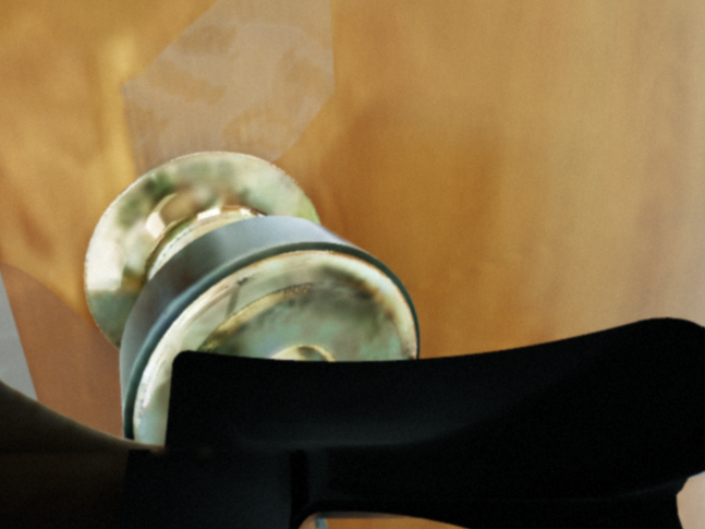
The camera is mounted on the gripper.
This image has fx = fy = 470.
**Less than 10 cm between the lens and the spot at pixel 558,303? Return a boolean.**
False

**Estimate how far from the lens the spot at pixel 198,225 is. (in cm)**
12 cm

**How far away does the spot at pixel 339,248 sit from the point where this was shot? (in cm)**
8 cm

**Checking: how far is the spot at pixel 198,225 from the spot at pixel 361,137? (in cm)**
6 cm

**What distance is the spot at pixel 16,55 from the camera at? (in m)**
0.10 m

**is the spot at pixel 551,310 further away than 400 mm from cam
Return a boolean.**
False

